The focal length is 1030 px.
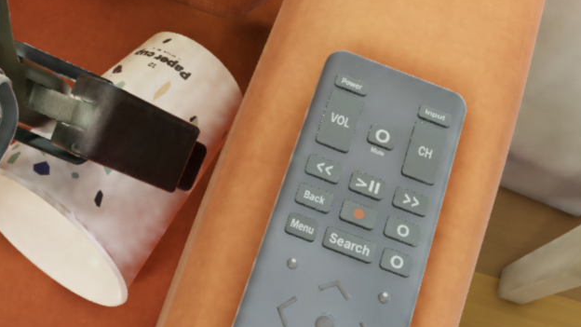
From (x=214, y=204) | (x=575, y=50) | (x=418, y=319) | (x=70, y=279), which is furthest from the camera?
(x=575, y=50)

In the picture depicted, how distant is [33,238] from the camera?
482 mm

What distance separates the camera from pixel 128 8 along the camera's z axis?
529 millimetres

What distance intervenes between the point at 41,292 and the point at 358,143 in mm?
240

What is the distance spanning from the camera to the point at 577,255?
81.7cm

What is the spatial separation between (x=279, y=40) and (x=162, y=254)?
0.19 m

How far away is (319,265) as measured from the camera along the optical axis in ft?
0.91

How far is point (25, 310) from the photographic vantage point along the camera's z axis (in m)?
0.48

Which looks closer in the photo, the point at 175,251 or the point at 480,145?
the point at 480,145

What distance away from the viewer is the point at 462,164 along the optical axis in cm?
32.1

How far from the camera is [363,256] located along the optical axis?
28.0 cm

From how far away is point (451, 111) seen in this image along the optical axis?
0.31 m

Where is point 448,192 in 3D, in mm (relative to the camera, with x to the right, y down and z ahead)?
(48, 9, 316)

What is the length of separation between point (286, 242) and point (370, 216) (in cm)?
2.5

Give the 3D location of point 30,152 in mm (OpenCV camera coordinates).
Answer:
(-109, -5, 425)

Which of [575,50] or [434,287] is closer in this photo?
[434,287]

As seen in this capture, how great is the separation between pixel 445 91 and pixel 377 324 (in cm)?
7.6
